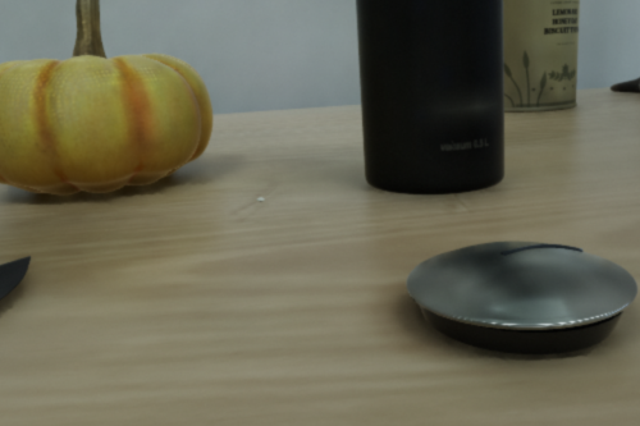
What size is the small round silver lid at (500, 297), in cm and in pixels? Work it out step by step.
Real size ~ 4.4 cm
Endpoints: (412, 297), (634, 297)
Apparent size = 634 - 412 = 222 px
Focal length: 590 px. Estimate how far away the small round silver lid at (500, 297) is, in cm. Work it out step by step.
Depth = focal length * real size / apparent size = 590 * 4.4 / 222 = 11.7 cm
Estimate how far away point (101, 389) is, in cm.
11.6
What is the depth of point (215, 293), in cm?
16.0
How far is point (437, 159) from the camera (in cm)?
24.7
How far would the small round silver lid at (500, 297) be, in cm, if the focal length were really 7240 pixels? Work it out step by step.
Depth = focal length * real size / apparent size = 7240 * 4.4 / 222 = 143.5 cm
